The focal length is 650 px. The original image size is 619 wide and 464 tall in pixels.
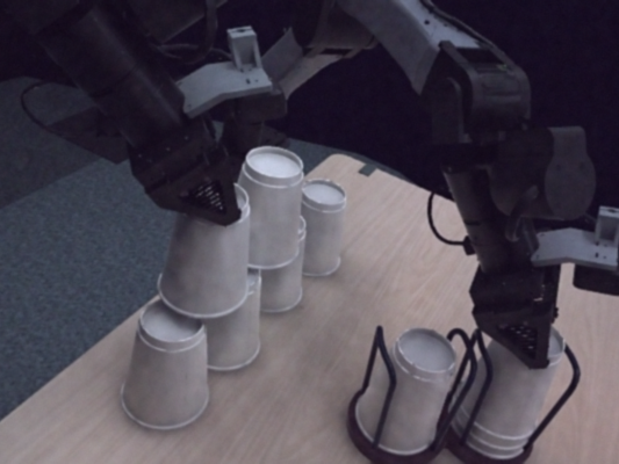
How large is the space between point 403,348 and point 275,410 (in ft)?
0.519

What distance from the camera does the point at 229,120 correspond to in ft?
3.296

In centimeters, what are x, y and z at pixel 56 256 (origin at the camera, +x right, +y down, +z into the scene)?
(-67.6, 6.7, 175.0)

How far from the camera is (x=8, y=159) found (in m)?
2.070

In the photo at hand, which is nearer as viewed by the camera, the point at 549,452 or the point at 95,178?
the point at 549,452

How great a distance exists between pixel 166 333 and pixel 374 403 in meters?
0.217

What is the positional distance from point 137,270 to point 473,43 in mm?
1364

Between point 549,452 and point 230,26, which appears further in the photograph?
point 230,26

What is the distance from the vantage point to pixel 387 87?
2.366 m

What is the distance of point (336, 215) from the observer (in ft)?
2.732

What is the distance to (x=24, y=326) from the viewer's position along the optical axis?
1.539m

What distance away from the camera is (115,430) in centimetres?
63.0

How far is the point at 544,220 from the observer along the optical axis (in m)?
2.114

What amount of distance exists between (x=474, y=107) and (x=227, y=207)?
221 mm

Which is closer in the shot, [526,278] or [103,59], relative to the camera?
[103,59]

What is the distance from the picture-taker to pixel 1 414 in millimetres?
1343

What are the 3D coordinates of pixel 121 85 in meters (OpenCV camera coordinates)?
(-0.132, -0.103, 0.460)
